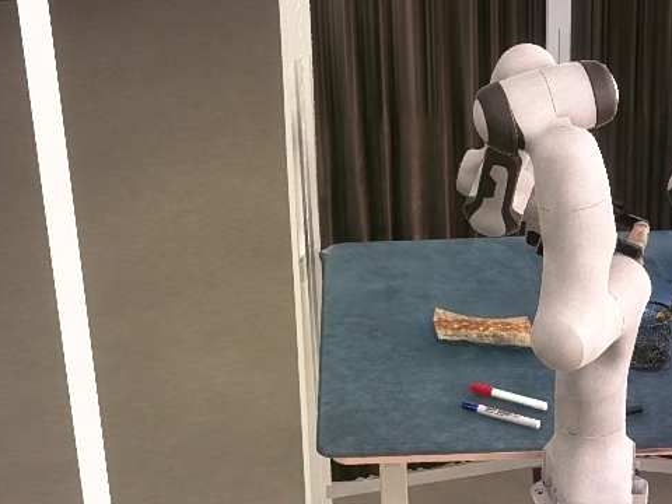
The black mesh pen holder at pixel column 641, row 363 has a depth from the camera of 3.5 m.
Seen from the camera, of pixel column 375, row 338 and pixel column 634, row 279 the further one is pixel column 375, row 338.
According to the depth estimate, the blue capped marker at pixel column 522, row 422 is 3.4 m from the camera.
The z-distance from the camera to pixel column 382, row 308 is 3.8 m.
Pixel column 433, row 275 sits 3.9 m from the camera.
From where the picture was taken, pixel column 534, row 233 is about 3.5 m away.
